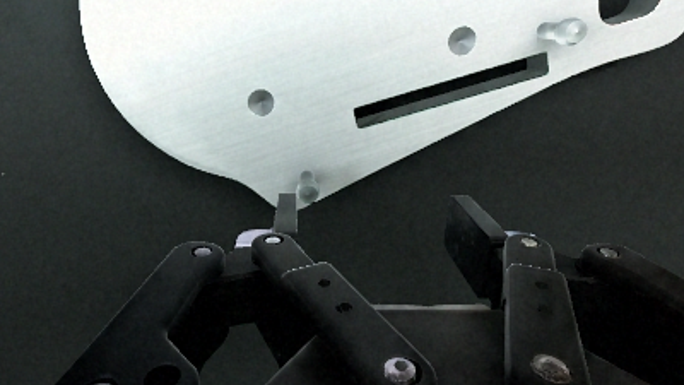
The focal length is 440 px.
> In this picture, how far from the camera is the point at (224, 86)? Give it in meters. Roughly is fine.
0.21m from the camera.
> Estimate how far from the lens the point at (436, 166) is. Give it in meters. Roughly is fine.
0.26m from the camera.
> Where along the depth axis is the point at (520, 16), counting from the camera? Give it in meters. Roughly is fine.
It's roughly 0.21m from the lens.
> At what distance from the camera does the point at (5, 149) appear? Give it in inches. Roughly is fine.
Depth: 9in.
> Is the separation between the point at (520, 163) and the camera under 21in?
yep
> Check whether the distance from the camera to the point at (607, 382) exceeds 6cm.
yep
